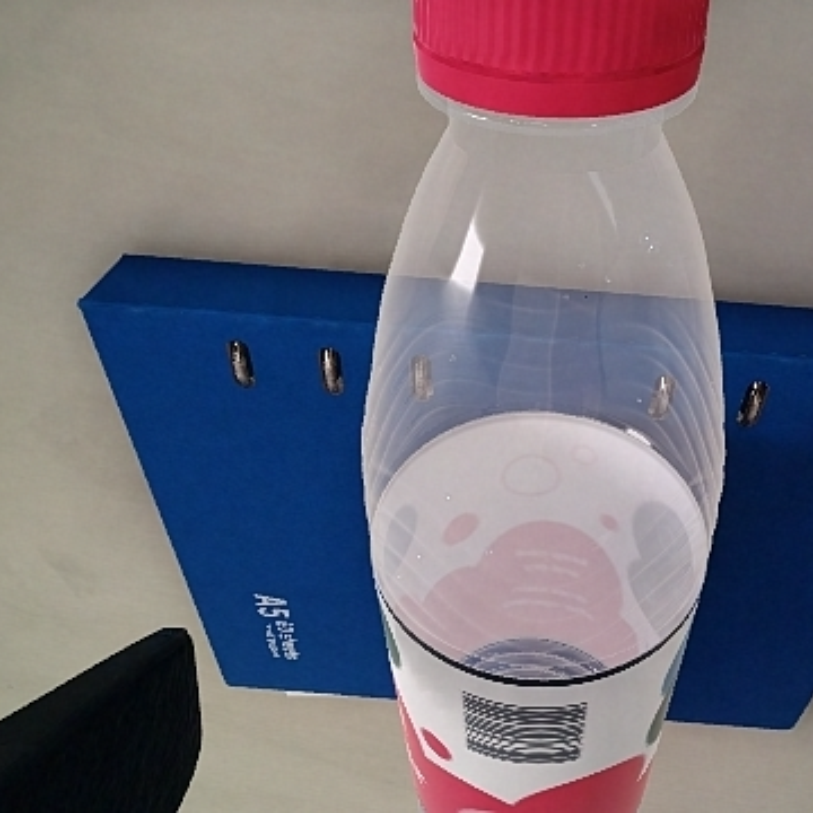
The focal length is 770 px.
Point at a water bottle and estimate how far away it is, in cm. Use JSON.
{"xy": [518, 642], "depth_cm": 11.5}
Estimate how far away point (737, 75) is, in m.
0.143
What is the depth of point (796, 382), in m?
0.159
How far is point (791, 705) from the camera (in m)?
0.246
